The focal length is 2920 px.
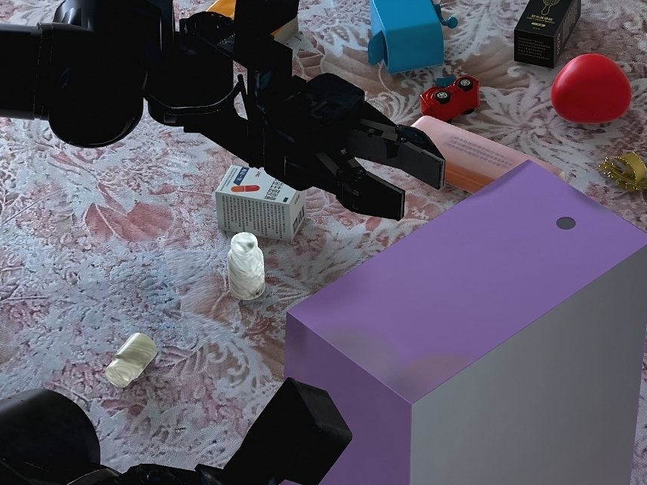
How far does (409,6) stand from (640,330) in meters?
0.645

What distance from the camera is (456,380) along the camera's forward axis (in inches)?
76.60

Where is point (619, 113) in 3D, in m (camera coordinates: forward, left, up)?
(2.573, -0.261, 0.114)

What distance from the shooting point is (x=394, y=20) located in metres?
2.644

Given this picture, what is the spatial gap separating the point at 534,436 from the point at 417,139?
0.309m

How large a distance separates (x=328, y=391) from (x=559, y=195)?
0.231 m

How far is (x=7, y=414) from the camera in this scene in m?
1.688

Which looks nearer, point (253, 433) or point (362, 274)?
point (253, 433)

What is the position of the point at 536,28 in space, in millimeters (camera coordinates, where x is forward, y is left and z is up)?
(2643, -193, 194)

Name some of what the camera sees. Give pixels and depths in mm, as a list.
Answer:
- small cream bottle [121,371]: 2345 mm
- black carton [551,39]: 2635 mm
- blue pencil sharpener [403,38]: 2631 mm
- small white bottle [246,277]: 2413 mm

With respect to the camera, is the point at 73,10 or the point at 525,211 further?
the point at 73,10

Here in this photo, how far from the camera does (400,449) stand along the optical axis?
195.8 cm

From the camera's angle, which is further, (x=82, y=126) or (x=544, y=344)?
(x=82, y=126)

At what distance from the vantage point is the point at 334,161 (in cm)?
226.6

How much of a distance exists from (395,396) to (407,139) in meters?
0.386

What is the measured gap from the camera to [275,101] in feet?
7.559

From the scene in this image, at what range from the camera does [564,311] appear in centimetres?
199.9

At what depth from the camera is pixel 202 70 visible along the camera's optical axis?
7.618ft
